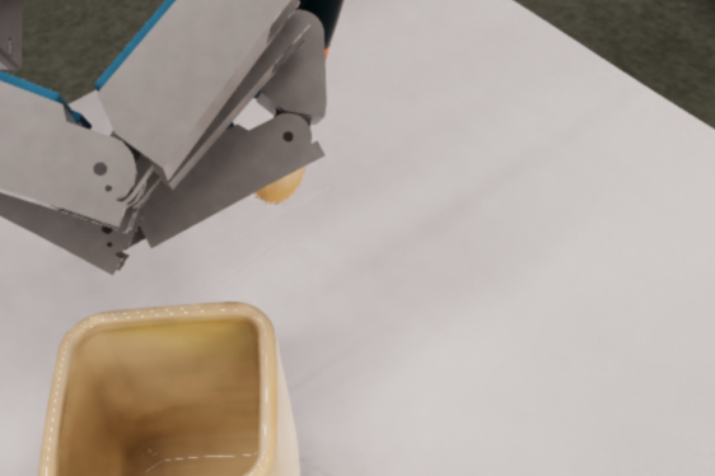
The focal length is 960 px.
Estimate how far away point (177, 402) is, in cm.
42.0
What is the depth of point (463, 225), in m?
0.54
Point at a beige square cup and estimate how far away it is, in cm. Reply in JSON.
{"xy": [192, 416], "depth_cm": 43.0}
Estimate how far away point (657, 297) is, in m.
0.51
